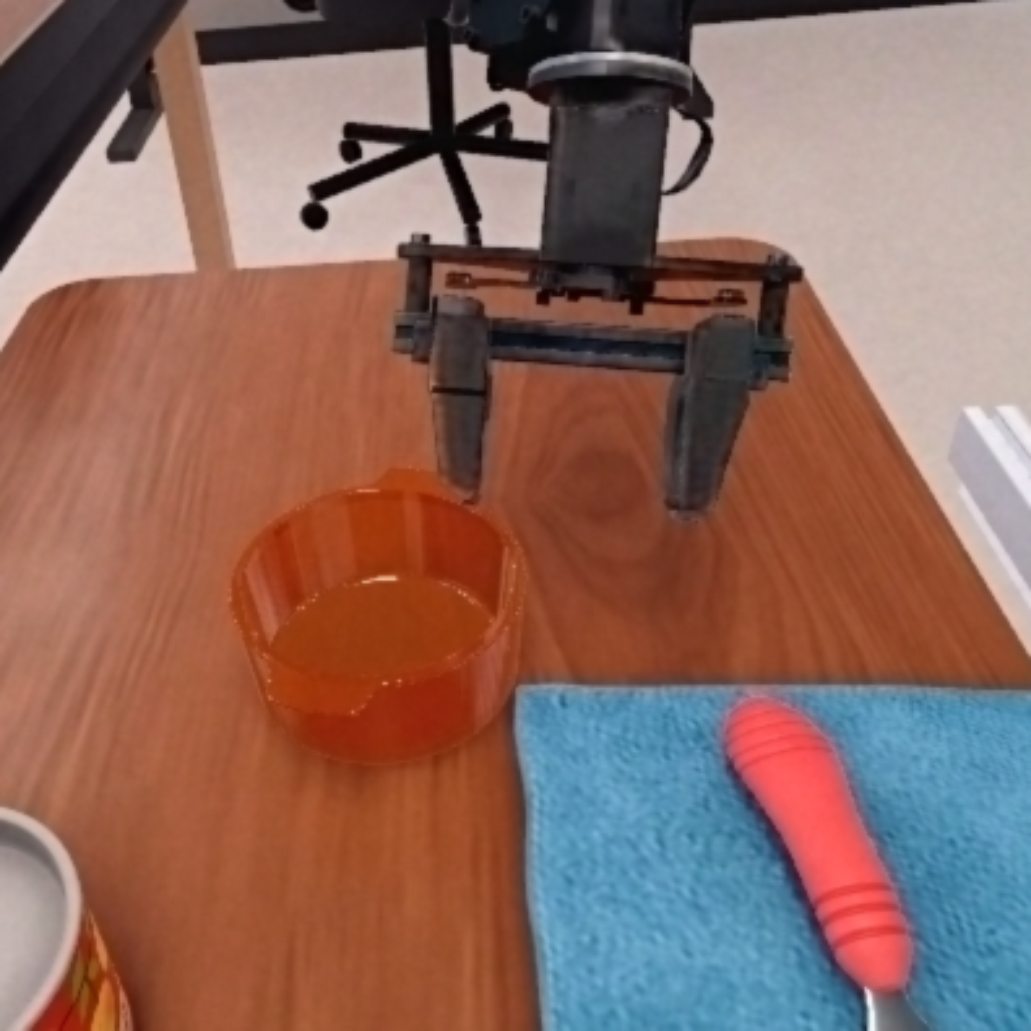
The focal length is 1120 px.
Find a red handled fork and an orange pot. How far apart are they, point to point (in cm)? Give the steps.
Red handled fork: at (811, 805), depth ≈ 26.2 cm
Orange pot: at (428, 613), depth ≈ 36.5 cm
Difference across the image ≈ 9.0 cm
Depth difference = 36.5 − 26.2 = 10.3 cm
Distance = √(difference across the image² + depth difference²) = √(9.0² + 10.3²) = 13.7 cm
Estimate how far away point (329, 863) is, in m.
0.296
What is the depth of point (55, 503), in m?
0.436
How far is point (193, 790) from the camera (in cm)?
31.9
